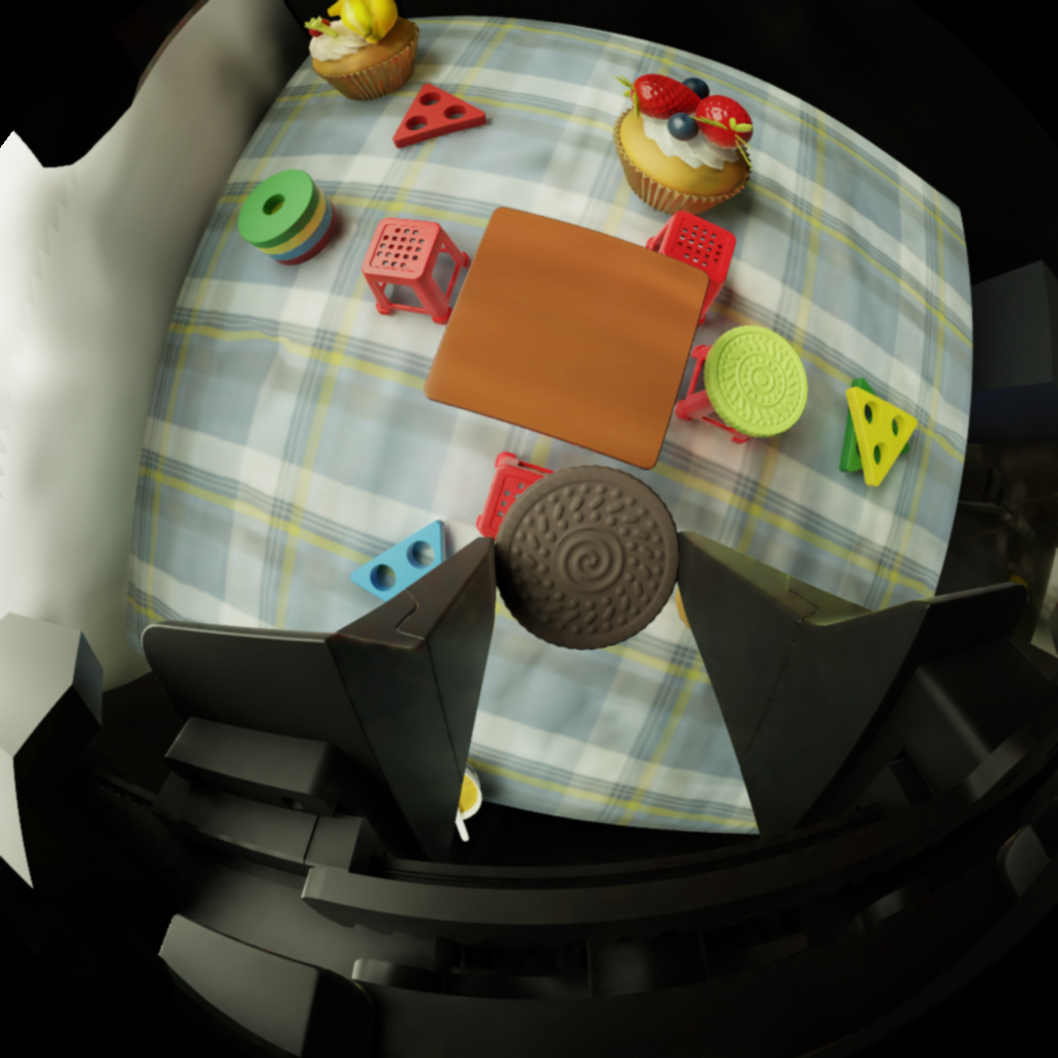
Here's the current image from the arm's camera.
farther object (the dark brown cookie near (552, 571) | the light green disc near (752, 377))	The light green disc.
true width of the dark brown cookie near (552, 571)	0.044 m.
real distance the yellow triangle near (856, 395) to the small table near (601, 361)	0.152 m.
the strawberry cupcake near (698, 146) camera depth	0.133 m.
